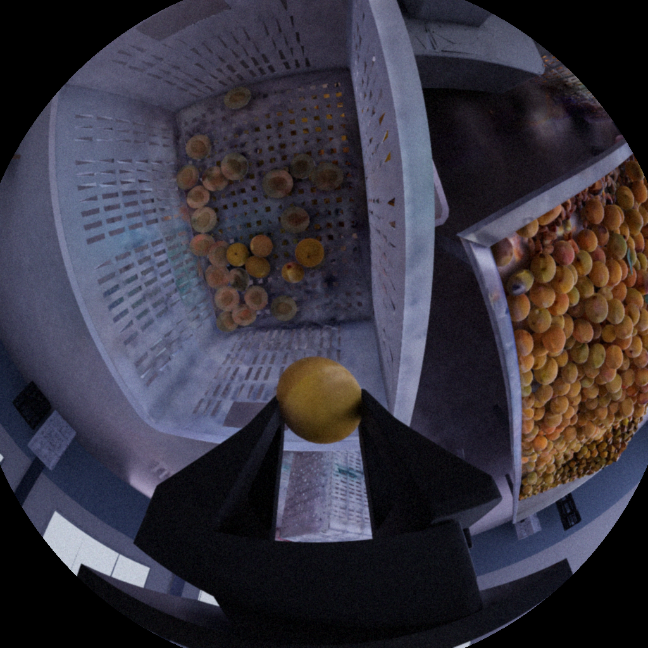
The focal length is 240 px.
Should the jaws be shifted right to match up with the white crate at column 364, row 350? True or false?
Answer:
true
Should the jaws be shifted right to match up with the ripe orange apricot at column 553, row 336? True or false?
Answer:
true
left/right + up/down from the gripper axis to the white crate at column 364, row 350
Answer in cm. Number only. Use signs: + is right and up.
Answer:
[7.0, -12.0]
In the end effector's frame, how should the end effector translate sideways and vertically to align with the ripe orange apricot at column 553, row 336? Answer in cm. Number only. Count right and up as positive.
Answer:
[35.6, -4.6]
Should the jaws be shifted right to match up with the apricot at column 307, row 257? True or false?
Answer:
false
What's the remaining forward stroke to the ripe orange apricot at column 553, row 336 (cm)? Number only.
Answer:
12.9
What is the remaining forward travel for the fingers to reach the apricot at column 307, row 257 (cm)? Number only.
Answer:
27.8
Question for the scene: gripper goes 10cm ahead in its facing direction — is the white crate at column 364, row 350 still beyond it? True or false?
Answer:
true
